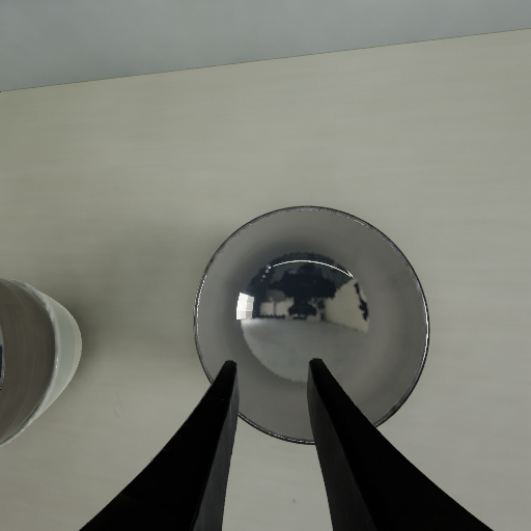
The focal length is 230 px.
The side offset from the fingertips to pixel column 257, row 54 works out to 13 millimeters left.
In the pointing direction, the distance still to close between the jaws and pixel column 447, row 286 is 101 millimeters.
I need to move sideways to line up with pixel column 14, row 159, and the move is 318 millimeters left.
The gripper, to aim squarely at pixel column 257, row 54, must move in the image up.
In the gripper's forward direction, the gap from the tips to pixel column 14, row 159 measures 237 millimeters.
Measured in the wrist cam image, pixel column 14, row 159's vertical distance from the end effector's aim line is 113 millimeters up.
